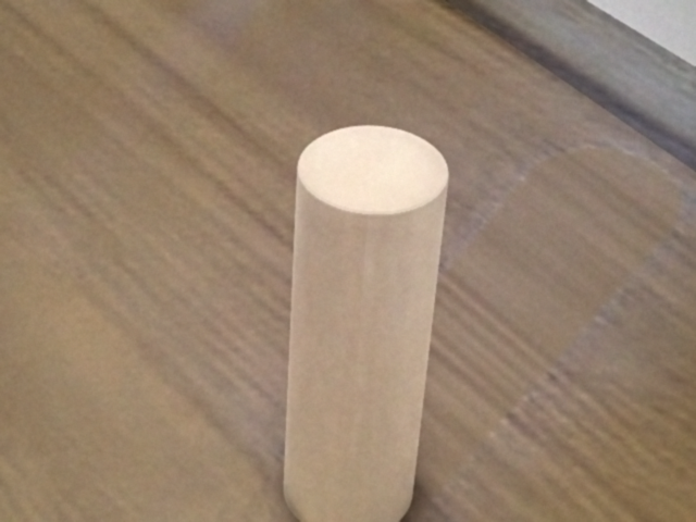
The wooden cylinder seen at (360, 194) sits 307 mm from the camera.
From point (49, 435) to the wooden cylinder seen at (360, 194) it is 116 mm.
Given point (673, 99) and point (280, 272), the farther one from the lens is point (673, 99).
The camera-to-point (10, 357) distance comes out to 399 mm.
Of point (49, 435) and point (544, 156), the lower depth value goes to point (49, 435).
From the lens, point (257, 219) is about 447 mm away.
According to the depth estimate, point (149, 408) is 387 mm from the camera.
